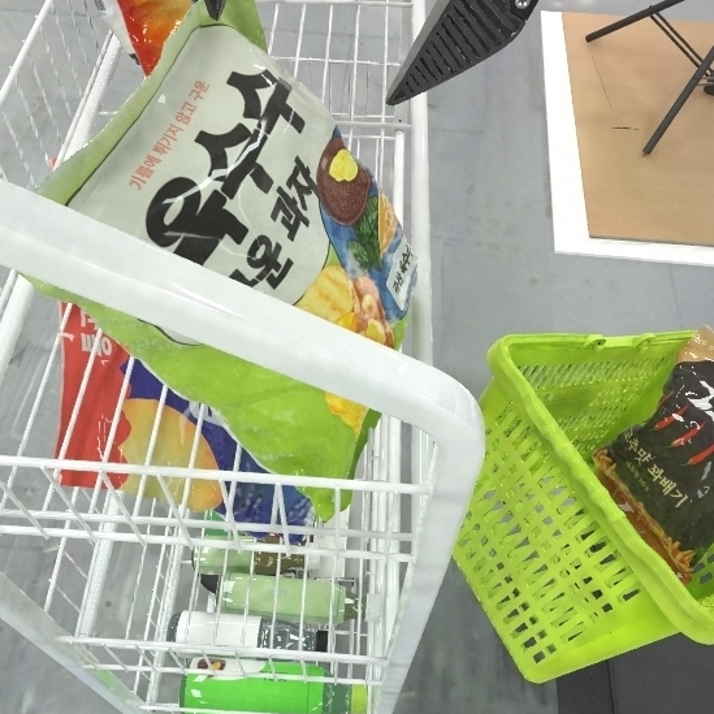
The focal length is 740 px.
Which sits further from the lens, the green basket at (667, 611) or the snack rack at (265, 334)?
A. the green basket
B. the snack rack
A. the green basket
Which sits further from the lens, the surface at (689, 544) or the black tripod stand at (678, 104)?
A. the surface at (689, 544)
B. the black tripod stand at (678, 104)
B. the black tripod stand at (678, 104)
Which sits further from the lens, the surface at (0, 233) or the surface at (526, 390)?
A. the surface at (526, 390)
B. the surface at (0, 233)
A. the surface at (526, 390)
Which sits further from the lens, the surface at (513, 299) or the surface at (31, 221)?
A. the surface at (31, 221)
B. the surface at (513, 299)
B. the surface at (513, 299)
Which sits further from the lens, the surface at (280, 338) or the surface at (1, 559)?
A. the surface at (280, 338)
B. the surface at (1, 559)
B. the surface at (1, 559)
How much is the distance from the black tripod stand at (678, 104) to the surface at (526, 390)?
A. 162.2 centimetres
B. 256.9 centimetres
A. 162.2 centimetres
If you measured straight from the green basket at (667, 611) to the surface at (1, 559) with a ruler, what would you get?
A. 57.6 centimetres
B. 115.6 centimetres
B. 115.6 centimetres
